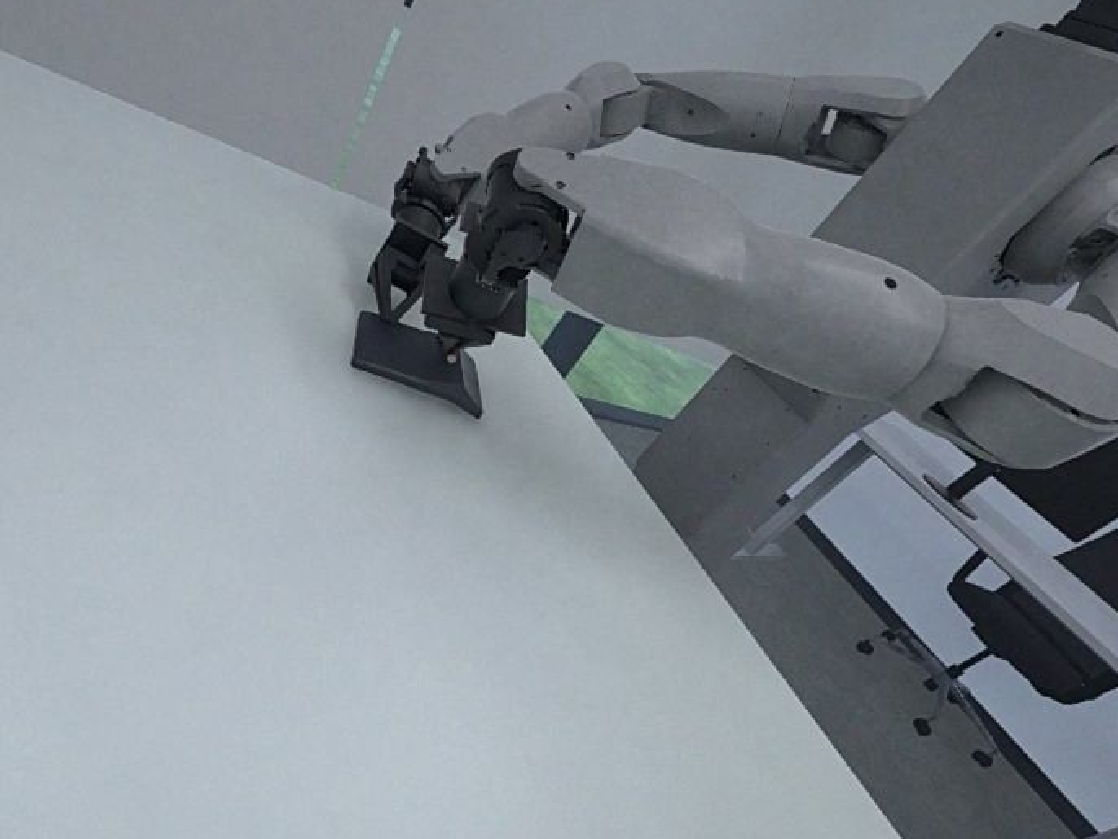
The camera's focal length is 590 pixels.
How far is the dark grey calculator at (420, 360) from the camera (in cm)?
66.5
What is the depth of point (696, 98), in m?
0.954
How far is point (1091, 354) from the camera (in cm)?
41.8
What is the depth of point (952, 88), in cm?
73.8
